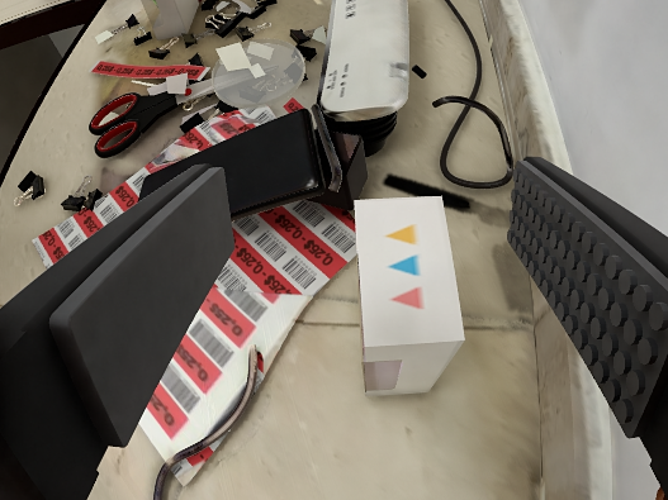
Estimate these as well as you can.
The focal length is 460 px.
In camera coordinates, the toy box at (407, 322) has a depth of 0.208 m.
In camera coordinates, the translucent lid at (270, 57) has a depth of 0.484 m.
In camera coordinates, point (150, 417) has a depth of 0.328 m.
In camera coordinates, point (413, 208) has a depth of 0.235 m.
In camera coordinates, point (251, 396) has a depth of 0.326 m.
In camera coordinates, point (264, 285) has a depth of 0.372 m.
